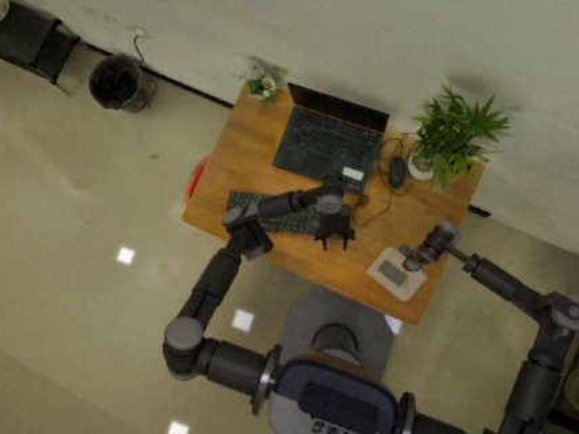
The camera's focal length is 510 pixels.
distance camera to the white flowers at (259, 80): 5.9 feet
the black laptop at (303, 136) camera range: 6.0 feet
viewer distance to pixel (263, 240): 4.8 feet
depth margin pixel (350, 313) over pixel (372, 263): 2.2 feet
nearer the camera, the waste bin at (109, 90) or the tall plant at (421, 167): the tall plant
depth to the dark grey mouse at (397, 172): 5.8 feet
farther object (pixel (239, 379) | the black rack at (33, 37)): the black rack at (33, 37)
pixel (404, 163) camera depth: 5.9 feet
